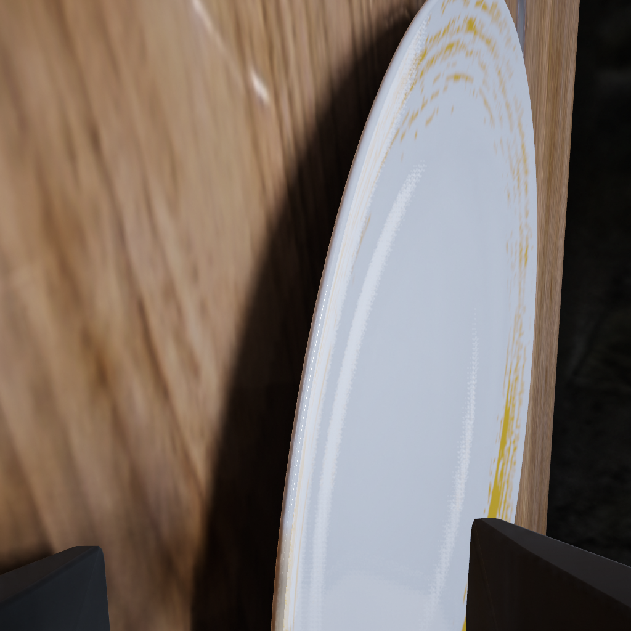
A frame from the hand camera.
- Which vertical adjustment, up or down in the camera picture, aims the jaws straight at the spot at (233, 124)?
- up
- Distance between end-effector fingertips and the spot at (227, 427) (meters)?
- 0.039 m
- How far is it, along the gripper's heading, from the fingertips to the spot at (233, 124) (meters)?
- 0.041 m
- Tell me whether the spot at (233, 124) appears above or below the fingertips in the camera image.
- above
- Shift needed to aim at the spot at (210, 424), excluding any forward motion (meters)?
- left: 0.013 m / up: 0.005 m
